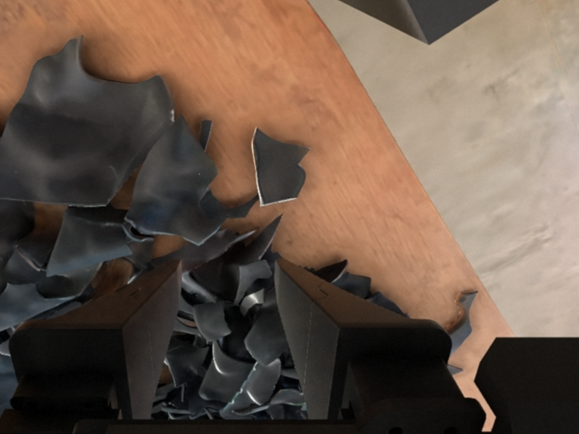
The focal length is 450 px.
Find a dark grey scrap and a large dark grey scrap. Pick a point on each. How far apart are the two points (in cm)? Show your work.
Dark grey scrap: at (283, 181), depth ~ 25.3 cm
Large dark grey scrap: at (70, 120), depth ~ 24.8 cm
Difference across the image ~ 12.1 cm
Depth difference = 25.3 - 24.8 = 0.5 cm
Total distance = sqrt(difference across the image**2 + depth difference**2) = sqrt(12.1**2 + 0.5**2) = 12.1 cm
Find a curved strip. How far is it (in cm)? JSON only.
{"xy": [456, 334], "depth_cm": 32.3}
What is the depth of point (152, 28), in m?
0.23
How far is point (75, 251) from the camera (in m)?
0.27
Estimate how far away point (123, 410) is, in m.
0.12
